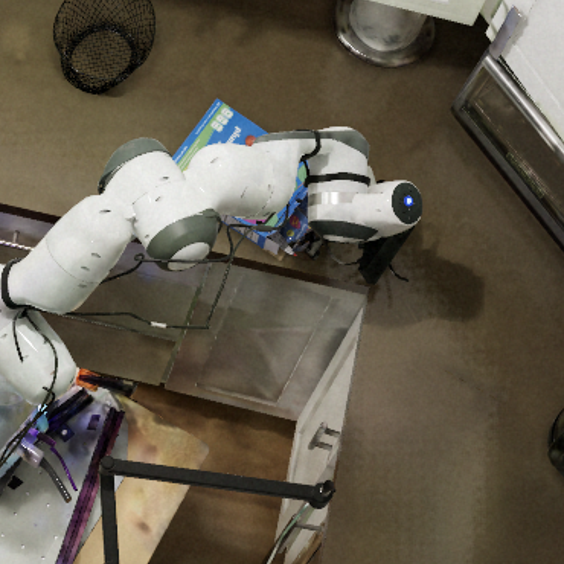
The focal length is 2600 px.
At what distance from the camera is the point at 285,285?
462.1 cm

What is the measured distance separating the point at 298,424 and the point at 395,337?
768mm

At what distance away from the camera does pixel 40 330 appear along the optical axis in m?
3.995

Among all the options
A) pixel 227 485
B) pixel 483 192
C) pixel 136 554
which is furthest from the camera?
pixel 483 192

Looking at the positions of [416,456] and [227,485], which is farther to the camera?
[416,456]

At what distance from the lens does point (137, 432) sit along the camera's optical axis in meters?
4.414

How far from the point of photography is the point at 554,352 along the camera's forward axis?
4.530m

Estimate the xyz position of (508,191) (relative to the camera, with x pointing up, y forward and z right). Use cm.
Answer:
(16.1, 462.5, 40.2)

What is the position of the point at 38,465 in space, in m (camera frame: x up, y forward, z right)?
(-0.301, 4.253, -0.399)

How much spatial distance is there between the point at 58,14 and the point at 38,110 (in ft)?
0.625

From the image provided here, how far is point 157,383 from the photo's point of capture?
5220 millimetres

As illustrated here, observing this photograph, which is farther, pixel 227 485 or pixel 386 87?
pixel 386 87

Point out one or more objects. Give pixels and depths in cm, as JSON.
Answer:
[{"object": "black wire mesh basket", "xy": [141, 61], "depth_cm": 449.9}]

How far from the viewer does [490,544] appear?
14.391 ft

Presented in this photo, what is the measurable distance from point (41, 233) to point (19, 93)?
0.818 ft

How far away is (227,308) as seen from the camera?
15.682 ft

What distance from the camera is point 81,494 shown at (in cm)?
431.9

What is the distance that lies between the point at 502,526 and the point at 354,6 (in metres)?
0.961
